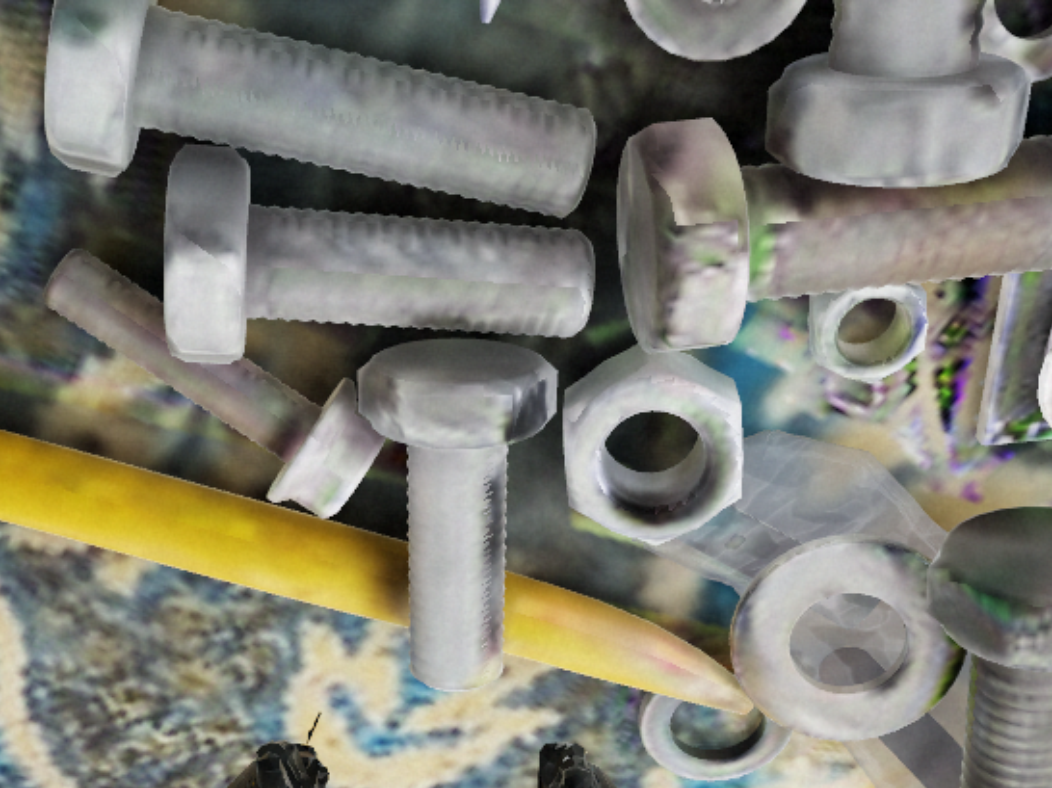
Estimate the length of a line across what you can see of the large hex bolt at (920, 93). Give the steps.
Real span ~ 2.0 cm
Edges: (769, 93), (1030, 93)
Span in pixels = 1030 - 769 = 261 px
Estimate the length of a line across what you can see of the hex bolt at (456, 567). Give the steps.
Real span ~ 3.5 cm
Edges: (456, 339), (456, 691)
Span in pixels = 691 - 339 = 352 px
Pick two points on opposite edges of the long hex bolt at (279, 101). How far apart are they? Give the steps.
Real span ~ 4.4 cm
Edges: (44, 80), (595, 130)
Span in pixels = sqrt((595 - 44)**2 + (130 - 80)**2) = 553 px
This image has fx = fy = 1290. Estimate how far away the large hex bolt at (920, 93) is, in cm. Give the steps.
Distance = focal length * real span / span in pixels = 1290 * 2.0 / 261 = 9.9 cm
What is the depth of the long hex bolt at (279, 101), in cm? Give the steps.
Distance = focal length * real span / span in pixels = 1290 * 4.4 / 553 = 10.3 cm
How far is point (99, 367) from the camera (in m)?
0.131
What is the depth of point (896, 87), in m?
0.097
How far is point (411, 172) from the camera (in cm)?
10.9
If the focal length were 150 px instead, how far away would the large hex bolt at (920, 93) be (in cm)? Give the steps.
Distance = focal length * real span / span in pixels = 150 * 2.0 / 261 = 1.1 cm
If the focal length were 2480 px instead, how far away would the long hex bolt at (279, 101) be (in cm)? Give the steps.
Distance = focal length * real span / span in pixels = 2480 * 4.4 / 553 = 19.7 cm
